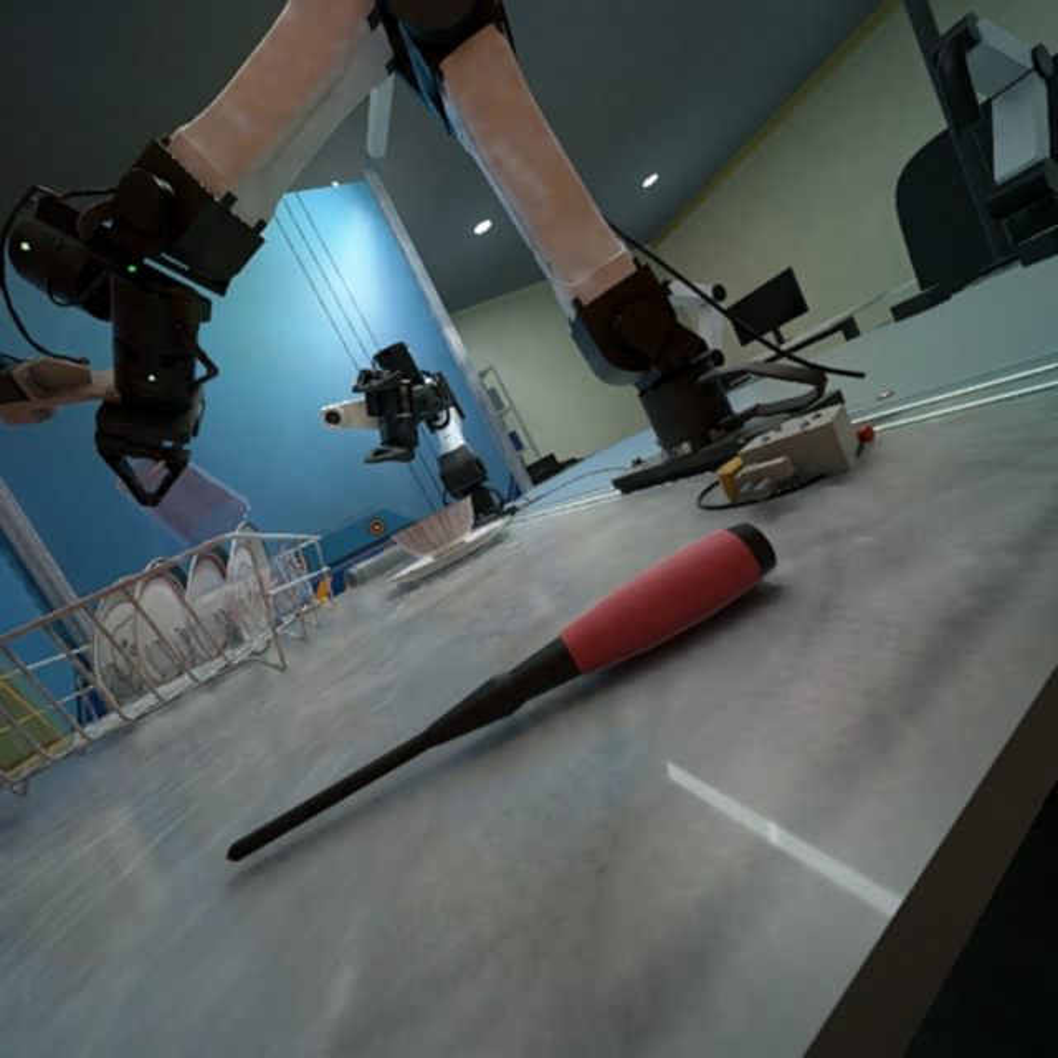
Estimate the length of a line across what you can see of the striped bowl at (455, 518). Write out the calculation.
Physical size ≈ 9.0 cm
Opposite edges: (405, 550), (472, 517)
Apparent size = √((472 − 405)² + (550 − 517)²) = 75 px
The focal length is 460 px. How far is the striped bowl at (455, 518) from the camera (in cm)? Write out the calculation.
Distance from the camera = focal length × physical size / apparent size = 460 × 9.0 / 75 = 55.2 cm
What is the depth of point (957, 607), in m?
0.085
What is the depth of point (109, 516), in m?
0.960
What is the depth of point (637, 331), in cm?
33.0
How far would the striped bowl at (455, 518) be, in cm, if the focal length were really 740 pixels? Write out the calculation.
Distance from the camera = focal length × physical size / apparent size = 740 × 9.0 / 75 = 88.8 cm
